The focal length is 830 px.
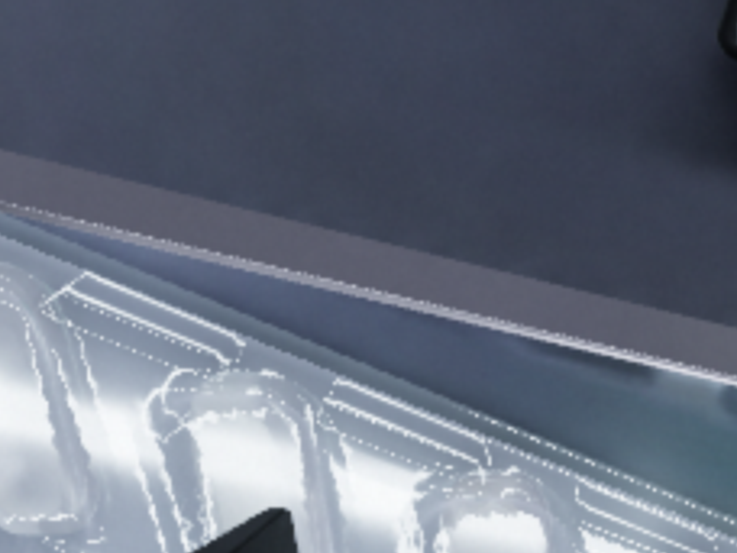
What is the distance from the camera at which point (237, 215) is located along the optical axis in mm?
237

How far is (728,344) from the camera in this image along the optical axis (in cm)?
20.7

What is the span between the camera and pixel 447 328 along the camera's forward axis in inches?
8.22

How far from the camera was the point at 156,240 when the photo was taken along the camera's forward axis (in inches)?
8.66

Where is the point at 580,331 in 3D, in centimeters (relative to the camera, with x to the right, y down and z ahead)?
(5.2, 1.4, 20.4)

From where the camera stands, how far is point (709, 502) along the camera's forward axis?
0.210 m

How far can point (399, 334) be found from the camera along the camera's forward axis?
0.213 m

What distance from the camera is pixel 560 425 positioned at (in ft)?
0.696

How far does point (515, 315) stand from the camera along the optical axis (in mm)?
208

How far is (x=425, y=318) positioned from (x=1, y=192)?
0.339ft

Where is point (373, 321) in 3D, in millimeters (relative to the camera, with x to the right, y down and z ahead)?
(3, 10, 214)

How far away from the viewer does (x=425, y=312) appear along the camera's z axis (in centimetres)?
20.8

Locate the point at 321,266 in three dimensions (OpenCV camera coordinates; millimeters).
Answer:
(-9, -3, 218)
